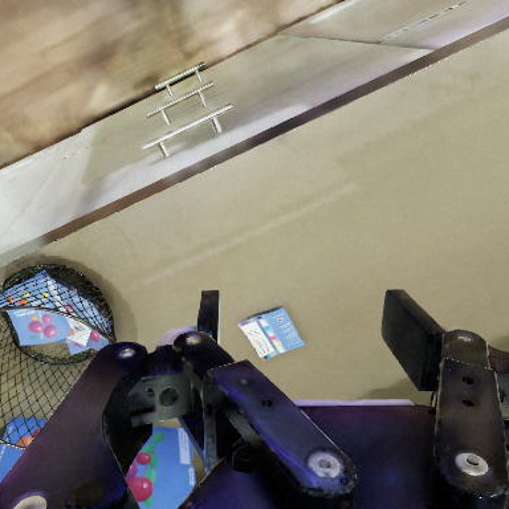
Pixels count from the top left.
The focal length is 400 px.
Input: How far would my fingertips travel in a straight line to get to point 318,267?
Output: Approx. 353 mm
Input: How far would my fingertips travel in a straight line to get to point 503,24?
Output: Approx. 444 mm
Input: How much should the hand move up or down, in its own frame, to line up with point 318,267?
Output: 106 mm down
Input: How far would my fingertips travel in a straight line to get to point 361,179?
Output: Approx. 333 mm
